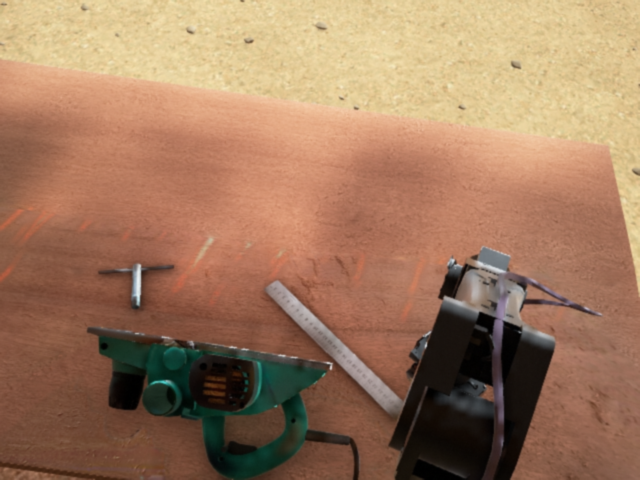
Estimate the camera's range to the green electric planer seen at (192, 384). 80.9 centimeters.
Find the real distance, not the image one, between the green electric planer seen at (192, 384) and the spot at (269, 239). 35.7 centimeters.
I want to know how far the spot at (333, 266) is from the camera. 109.9 centimeters.
The spot at (504, 235) — depth? 115.7 centimeters.
